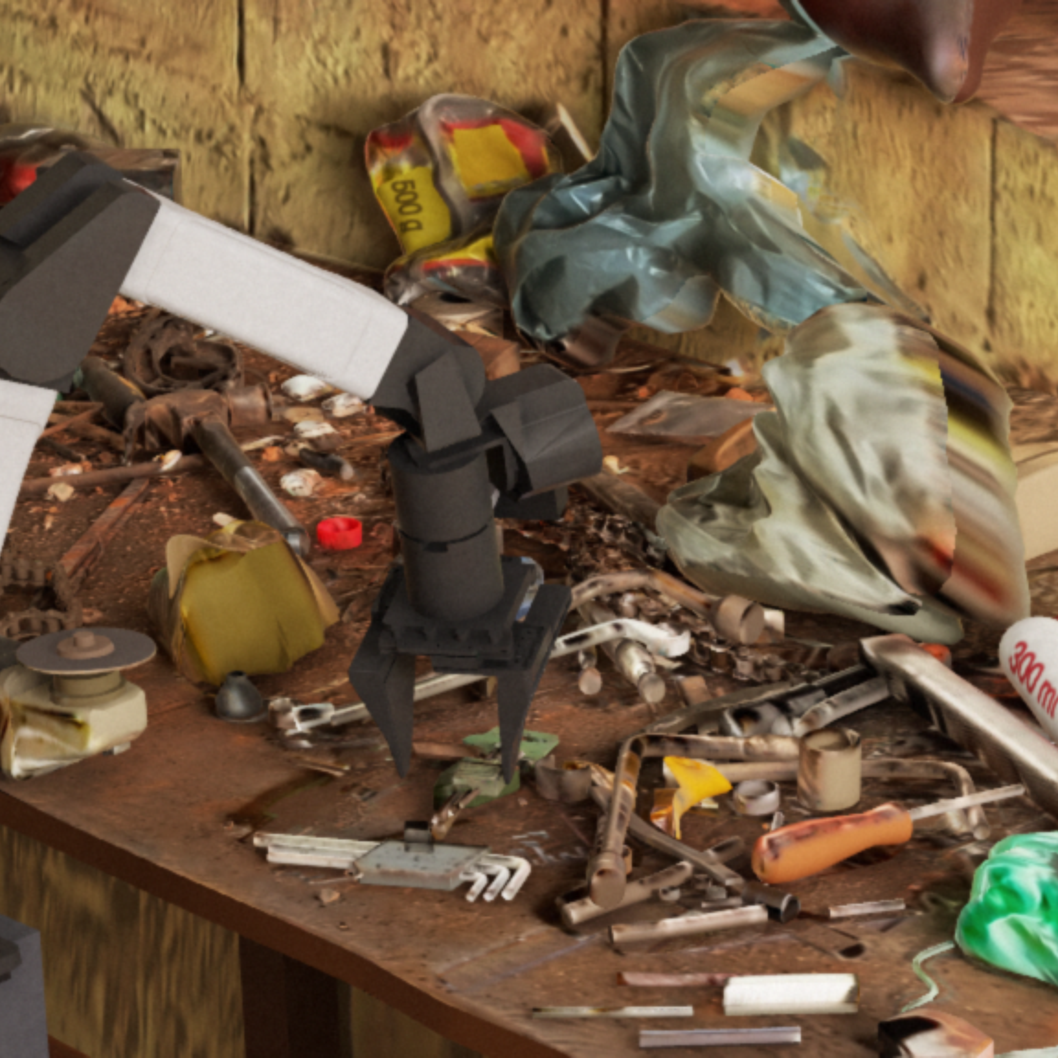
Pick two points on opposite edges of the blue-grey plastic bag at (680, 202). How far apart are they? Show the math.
Real span ~ 21.3 cm
Edges: (649, 31), (703, 326)
Span in the image = sqrt((703 - 649)**2 + (326 - 31)**2) = 300 px
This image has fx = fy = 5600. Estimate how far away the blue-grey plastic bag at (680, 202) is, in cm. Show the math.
Distance from the camera = focal length * real span / span in the image = 5600 * 21.3 / 300 = 397.6 cm
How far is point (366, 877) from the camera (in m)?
3.250
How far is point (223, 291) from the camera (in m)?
3.153
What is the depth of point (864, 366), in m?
3.587
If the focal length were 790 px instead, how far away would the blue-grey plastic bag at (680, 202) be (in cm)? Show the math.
Distance from the camera = focal length * real span / span in the image = 790 * 21.3 / 300 = 56.1 cm
